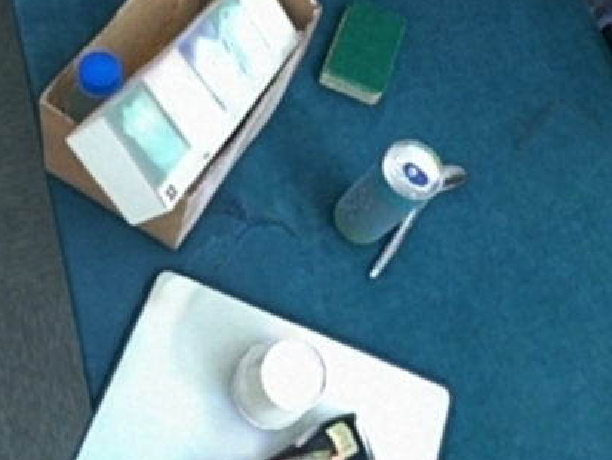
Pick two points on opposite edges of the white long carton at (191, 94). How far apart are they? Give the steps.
True size ≈ 7.8 cm
Endpoints: (155, 56), (229, 134)
Size in the image = √((229 − 155)² + (134 − 56)²) = 108 px
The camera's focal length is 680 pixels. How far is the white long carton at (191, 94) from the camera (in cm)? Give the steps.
Distance = focal length × true size ÷ size in the image = 680 × 7.8 ÷ 108 = 49.1 cm
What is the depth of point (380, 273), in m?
0.68
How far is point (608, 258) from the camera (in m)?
0.74
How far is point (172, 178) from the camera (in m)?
0.45
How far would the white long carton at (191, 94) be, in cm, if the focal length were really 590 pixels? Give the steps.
Distance = focal length × true size ÷ size in the image = 590 × 7.8 ÷ 108 = 42.6 cm
